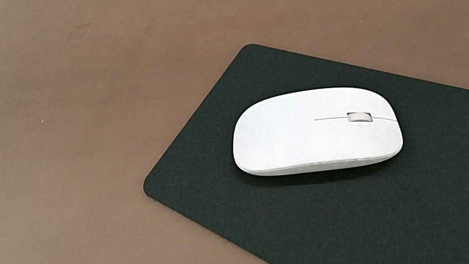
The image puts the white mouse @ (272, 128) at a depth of 191 mm.
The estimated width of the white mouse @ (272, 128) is 57 mm.
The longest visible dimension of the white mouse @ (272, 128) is 110 mm.
